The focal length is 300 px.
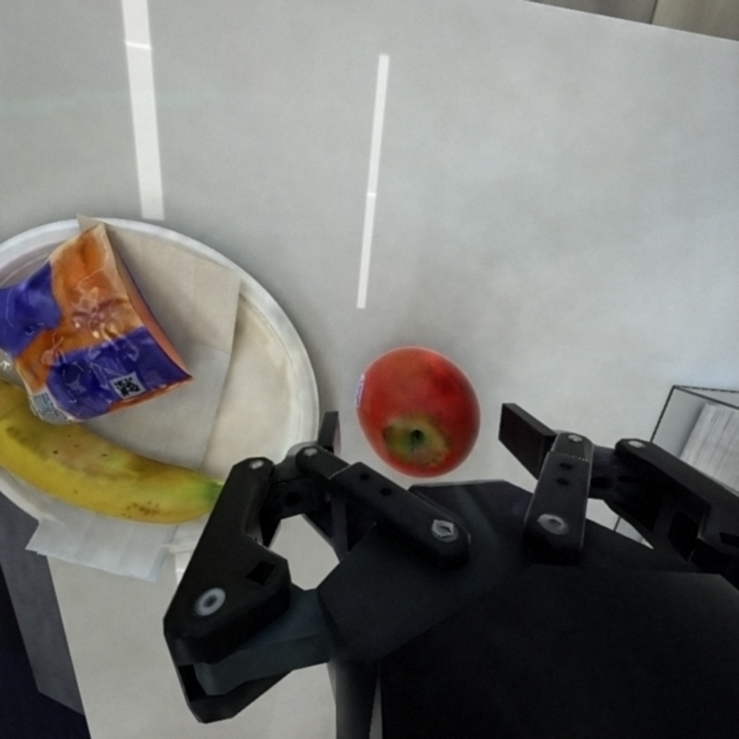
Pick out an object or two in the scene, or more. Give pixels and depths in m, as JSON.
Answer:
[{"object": "red apple", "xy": [426, 407], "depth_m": 0.146}, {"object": "snack bag", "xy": [73, 317], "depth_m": 0.153}]

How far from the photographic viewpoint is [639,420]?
23.7 centimetres

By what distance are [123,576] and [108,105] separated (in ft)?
1.109

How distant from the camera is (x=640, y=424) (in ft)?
0.782

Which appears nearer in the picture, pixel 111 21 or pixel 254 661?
pixel 254 661

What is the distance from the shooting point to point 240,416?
0.716 feet

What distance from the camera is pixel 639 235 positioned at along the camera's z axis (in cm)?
19.8

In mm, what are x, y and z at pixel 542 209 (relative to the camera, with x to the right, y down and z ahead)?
(109, -101, 191)

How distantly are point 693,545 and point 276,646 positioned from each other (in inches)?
4.72

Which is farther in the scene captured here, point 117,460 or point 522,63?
point 117,460

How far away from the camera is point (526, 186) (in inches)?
7.35

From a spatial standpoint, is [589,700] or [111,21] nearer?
[589,700]

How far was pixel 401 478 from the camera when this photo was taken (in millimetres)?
242

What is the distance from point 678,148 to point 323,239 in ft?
0.734

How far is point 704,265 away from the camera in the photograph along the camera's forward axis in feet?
0.674

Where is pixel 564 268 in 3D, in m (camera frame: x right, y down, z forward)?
(0.130, -0.067, 0.202)

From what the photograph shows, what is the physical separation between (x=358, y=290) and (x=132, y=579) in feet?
1.007

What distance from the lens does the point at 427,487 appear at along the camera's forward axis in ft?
0.318
